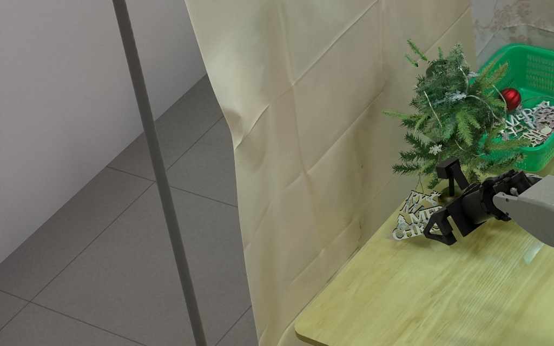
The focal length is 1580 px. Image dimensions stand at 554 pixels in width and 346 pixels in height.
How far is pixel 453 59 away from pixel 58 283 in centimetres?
178.8

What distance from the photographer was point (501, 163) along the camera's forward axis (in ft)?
10.742

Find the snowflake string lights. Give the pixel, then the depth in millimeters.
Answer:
(462, 96), 3197 millimeters

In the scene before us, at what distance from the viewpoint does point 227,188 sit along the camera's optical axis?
15.782 feet

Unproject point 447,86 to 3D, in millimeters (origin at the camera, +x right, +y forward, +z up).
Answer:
(348, 3235, 177)

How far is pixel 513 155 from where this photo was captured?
326.2 cm

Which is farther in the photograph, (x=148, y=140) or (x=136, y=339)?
(x=136, y=339)

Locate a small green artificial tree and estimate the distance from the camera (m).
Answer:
[446, 78], 3.222 m

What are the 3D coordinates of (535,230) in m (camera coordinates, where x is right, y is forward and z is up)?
(0.454, 2.779, -0.101)

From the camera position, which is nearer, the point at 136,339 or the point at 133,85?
the point at 133,85

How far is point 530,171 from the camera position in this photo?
3466mm

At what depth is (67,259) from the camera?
4.650 meters

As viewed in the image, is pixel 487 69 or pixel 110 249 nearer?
pixel 487 69

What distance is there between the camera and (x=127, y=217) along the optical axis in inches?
187.79

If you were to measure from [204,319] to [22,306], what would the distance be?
547 mm

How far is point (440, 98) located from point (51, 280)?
5.711ft

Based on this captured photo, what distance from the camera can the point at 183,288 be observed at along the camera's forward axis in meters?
2.982

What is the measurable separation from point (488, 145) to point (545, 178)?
431mm

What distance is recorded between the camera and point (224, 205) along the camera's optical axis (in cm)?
474.7
